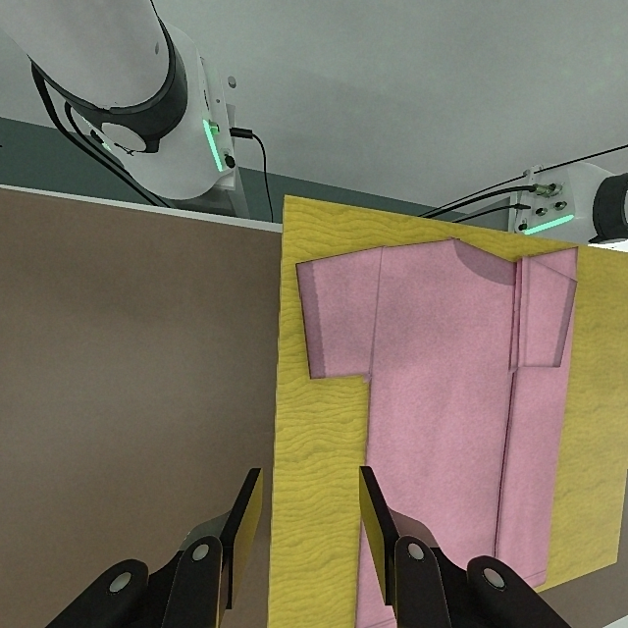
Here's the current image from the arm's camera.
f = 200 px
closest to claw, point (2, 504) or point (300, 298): Point (300, 298)
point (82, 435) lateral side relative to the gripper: Left
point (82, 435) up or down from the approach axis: Down
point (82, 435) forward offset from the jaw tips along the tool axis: 0.121 meters
